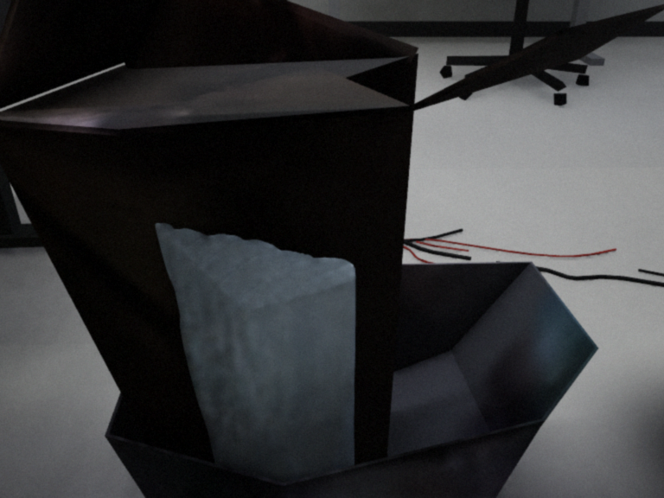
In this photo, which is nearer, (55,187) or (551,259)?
(55,187)

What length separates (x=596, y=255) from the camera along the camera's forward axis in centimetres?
132.1

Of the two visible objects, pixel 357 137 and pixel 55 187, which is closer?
pixel 55 187

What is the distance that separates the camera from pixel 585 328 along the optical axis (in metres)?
1.086

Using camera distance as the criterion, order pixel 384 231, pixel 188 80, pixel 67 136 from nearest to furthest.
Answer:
pixel 67 136
pixel 188 80
pixel 384 231

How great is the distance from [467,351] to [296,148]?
450 millimetres

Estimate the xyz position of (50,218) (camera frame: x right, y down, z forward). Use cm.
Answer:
(-19.6, -2.1, 42.7)

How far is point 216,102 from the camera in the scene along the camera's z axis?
406 millimetres

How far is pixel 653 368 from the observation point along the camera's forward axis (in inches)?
38.96

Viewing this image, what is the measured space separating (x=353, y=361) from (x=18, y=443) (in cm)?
60.7

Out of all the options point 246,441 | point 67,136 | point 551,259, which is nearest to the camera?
point 67,136

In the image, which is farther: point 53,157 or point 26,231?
point 26,231

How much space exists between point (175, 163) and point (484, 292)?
48.7 centimetres

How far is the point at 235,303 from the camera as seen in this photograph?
447mm

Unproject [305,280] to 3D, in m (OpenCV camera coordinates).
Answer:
(-0.020, 0.024, 0.457)

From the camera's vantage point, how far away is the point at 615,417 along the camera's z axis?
895 millimetres

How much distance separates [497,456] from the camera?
531 millimetres

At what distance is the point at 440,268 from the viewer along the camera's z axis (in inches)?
30.13

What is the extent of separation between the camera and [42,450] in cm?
84.9

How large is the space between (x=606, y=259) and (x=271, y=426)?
1.036m

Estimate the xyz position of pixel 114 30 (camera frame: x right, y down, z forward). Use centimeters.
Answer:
(-16.9, -17.0, 47.7)

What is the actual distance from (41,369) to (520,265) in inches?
30.25

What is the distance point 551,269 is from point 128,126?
1.086 m
